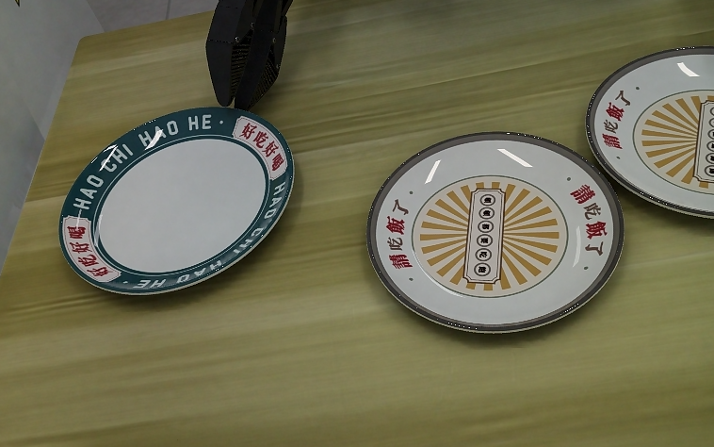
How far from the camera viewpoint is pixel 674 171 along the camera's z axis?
495 millimetres

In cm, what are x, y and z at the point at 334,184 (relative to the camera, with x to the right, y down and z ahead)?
(-1.8, -3.2, 55.5)

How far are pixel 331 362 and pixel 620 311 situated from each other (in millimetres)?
193

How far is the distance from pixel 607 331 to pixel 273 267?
0.241 meters

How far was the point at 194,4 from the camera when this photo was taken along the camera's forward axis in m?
2.190

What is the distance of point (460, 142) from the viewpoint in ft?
1.753

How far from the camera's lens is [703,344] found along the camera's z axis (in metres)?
0.414

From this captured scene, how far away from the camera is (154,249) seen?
0.537 m

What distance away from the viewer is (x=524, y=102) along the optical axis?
57.4 centimetres

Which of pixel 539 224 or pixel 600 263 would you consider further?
pixel 539 224

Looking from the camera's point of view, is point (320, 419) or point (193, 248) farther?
point (193, 248)

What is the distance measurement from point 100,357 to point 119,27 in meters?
1.935

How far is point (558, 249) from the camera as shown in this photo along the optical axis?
0.471 m

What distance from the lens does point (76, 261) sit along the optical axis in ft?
1.723

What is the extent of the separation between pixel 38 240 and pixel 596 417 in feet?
1.520

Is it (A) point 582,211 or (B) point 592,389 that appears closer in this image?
(B) point 592,389

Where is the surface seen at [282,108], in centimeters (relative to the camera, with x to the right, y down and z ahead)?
(-7.0, -10.6, 62.7)
